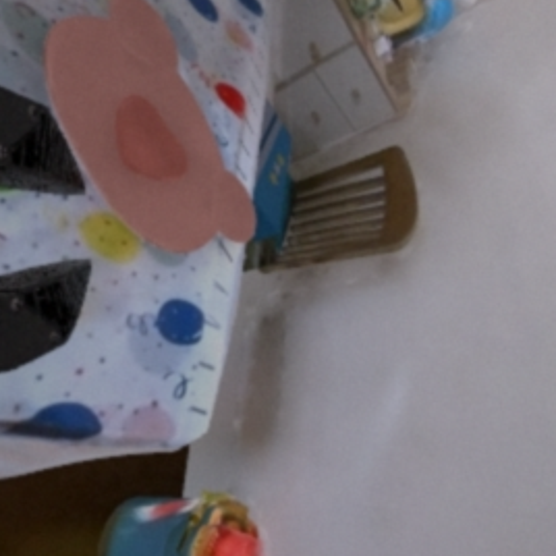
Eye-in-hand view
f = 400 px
Let me know whether the heart-shaped dish exceeds 4 cm in width. Reply YES or NO.
YES

please estimate depth for the pink plate
Use a full sentence.
The pink plate lies at roughly 37.3 cm from the camera.

Estimate how far from the lens the heart-shaped dish is. Use a full sentence.
In camera coordinates, the heart-shaped dish has a depth of 33.7 cm.

